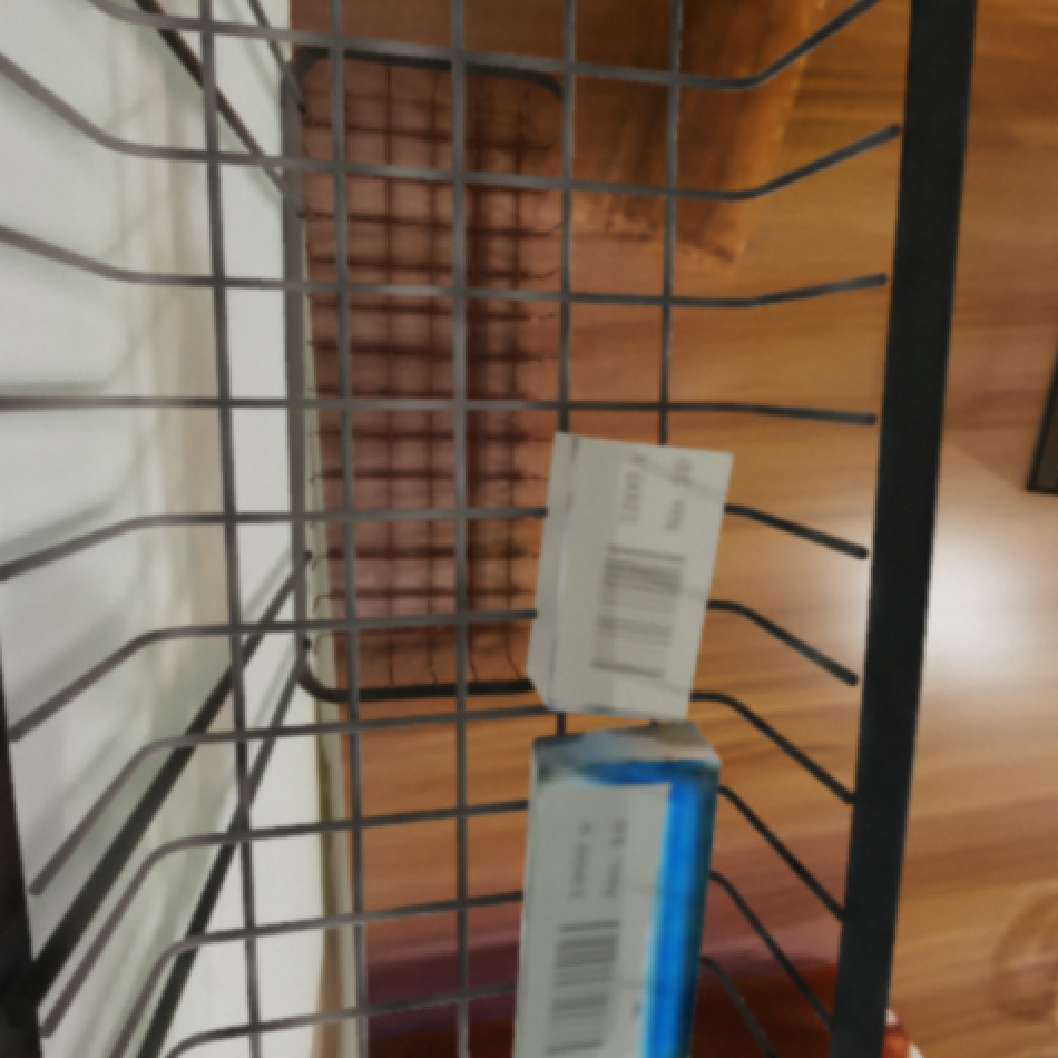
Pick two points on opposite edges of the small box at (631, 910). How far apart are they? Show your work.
Actual span ~ 3.8 cm
Edges: (523, 903), (705, 915)
Span in the image = sqrt((705 - 523)**2 + (915 - 903)**2) = 182 px
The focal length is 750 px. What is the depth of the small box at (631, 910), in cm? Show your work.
Distance from the camera = focal length * actual span / span in the image = 750 * 3.8 / 182 = 15.7 cm
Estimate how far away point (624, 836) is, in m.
0.148
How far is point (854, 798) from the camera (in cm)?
12.5
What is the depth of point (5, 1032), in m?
0.095
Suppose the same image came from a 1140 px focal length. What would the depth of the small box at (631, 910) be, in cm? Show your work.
Distance from the camera = focal length * actual span / span in the image = 1140 * 3.8 / 182 = 23.8 cm
